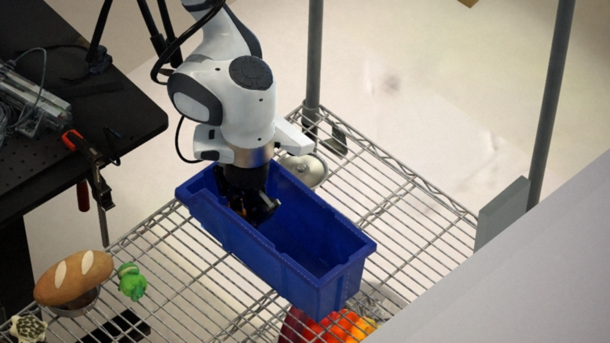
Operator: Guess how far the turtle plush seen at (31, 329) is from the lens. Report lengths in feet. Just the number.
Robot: 9.5
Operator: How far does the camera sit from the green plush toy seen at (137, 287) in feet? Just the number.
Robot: 9.7
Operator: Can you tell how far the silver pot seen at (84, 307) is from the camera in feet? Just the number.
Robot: 9.6
